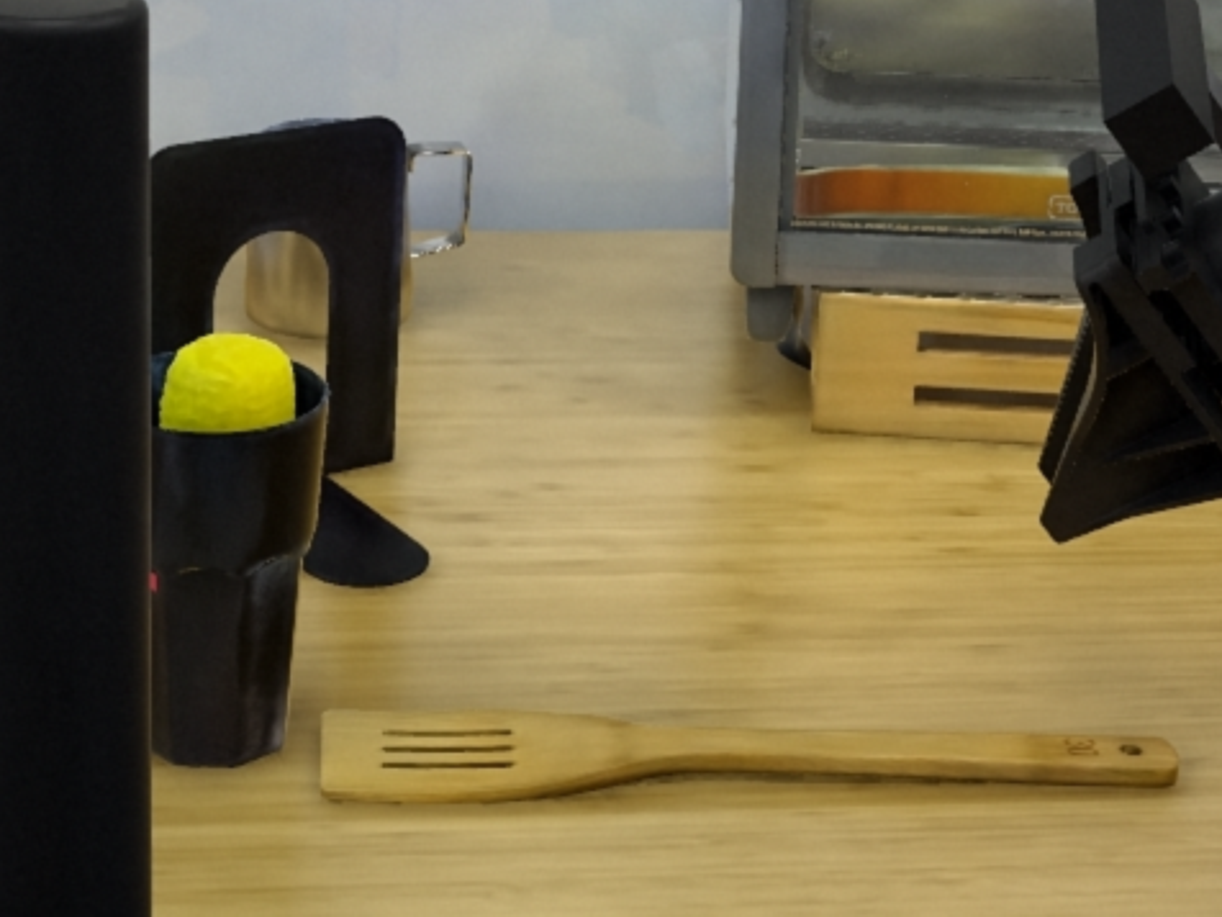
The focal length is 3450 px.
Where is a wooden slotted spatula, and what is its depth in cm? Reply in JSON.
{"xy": [501, 756], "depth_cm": 119.0}
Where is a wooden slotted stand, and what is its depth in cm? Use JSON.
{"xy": [856, 389], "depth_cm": 148.6}
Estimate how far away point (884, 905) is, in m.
1.122
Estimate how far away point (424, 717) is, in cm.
121.6
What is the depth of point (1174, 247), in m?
1.092
